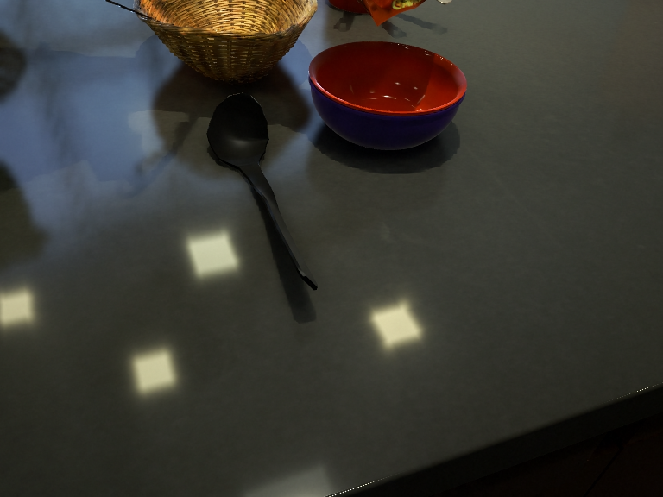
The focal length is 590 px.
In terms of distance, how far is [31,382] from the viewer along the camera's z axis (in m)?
0.314

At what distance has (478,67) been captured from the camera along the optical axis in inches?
25.25

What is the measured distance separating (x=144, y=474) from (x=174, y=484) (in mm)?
16

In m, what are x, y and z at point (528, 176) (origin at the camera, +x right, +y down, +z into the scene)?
(0.165, -0.060, 0.490)

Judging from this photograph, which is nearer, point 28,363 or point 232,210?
point 28,363

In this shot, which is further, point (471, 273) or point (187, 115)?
point (187, 115)

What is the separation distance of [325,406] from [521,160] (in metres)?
0.304

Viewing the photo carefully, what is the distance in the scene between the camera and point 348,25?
27.79 inches

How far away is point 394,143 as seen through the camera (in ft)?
1.578

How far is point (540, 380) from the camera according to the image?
0.337 m

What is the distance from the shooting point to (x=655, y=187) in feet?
1.608

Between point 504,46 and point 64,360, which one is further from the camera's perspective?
point 504,46

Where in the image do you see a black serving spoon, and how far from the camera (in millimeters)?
[237,146], 489 millimeters

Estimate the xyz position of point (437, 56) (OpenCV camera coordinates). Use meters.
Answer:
(0.097, -0.176, 0.538)

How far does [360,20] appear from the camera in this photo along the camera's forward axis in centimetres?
72.0

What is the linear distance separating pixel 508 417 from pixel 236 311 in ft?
0.555

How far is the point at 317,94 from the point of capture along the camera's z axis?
0.481 m

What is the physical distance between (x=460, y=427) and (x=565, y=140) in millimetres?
333

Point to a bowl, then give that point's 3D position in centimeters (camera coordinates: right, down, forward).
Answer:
(413,127), at (6.6, -9.7, 46.8)
